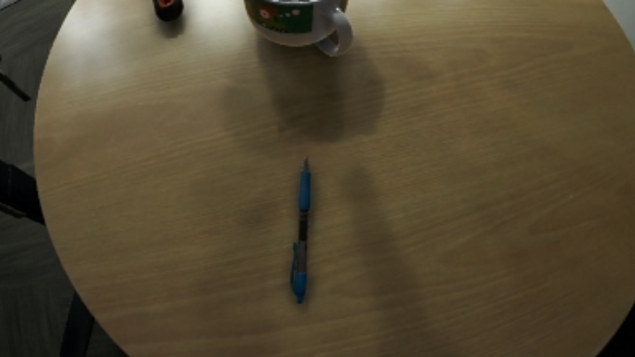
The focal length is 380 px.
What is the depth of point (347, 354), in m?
0.317
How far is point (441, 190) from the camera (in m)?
0.379
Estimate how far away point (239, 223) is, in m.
0.354
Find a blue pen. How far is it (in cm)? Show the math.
Location: (299, 248)
Edge pixels: (297, 303), (303, 157)
Span in the image = √((303 − 297)² + (303 − 157)²) = 146 px
Real span ≈ 13.8 cm
Distance = focal length × real span / span in the image = 380 × 13.8 / 146 = 35.9 cm
